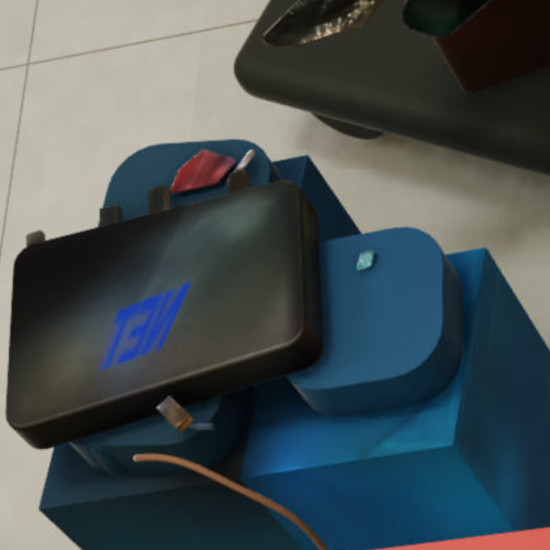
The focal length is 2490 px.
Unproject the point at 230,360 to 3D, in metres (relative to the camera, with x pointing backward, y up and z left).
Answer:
(-1.623, -0.055, 0.029)

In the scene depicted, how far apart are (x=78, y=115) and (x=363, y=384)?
2.488ft

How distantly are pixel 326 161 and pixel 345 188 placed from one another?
37mm

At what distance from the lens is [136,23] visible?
7.658ft

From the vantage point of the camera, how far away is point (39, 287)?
171.8cm

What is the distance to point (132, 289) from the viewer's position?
5.527ft

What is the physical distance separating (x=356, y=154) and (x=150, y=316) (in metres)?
0.526

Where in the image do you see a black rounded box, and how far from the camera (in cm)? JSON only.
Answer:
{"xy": [155, 287], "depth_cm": 167.8}

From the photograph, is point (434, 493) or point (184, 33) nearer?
point (434, 493)

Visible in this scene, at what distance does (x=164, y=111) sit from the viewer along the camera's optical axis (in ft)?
7.427

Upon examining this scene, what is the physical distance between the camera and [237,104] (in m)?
2.235

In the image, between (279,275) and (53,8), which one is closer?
(279,275)

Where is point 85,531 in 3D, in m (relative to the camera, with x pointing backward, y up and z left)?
(-1.741, -0.179, 0.132)

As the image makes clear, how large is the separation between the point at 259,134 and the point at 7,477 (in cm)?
37.5

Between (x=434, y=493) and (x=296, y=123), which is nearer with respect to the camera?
(x=434, y=493)

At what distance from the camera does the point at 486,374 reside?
167.3 centimetres

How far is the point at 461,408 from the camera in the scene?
162.7 centimetres

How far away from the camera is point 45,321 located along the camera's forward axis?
170.0 centimetres
